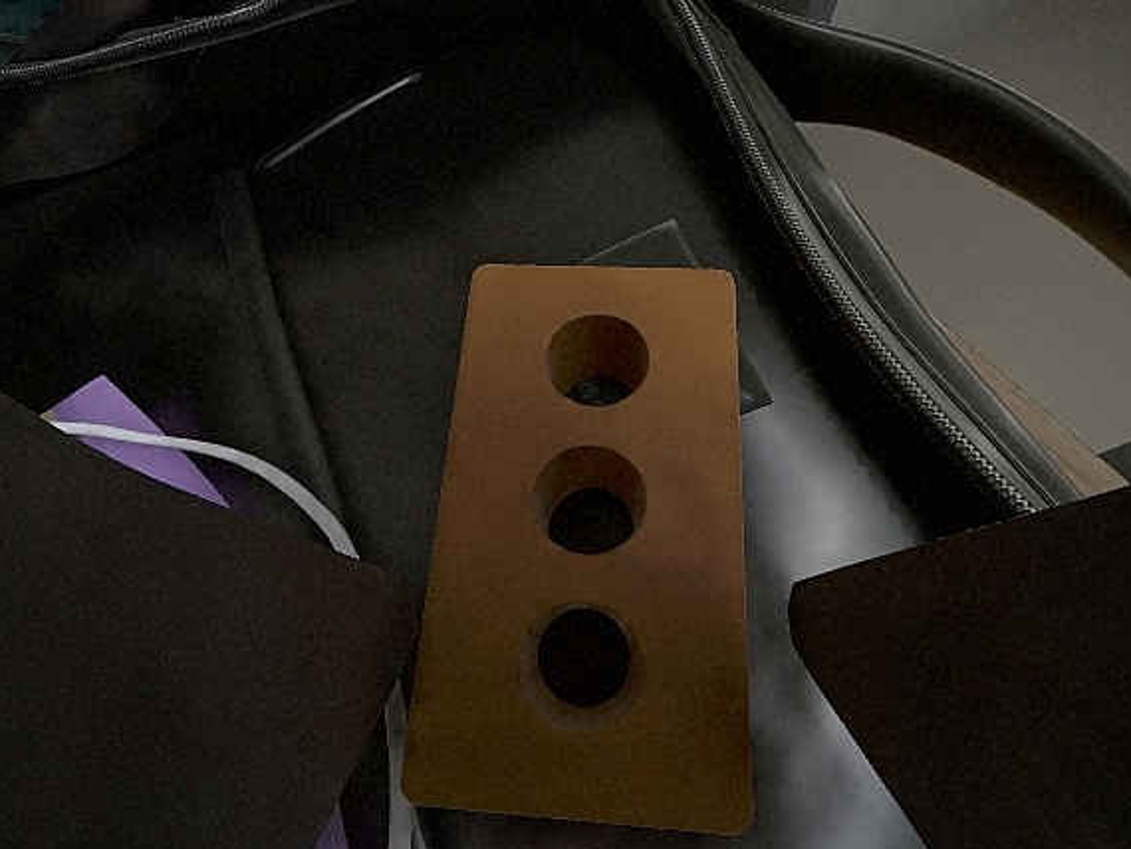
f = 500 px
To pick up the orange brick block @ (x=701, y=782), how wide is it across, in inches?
2.1
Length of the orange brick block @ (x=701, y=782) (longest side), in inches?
3.8
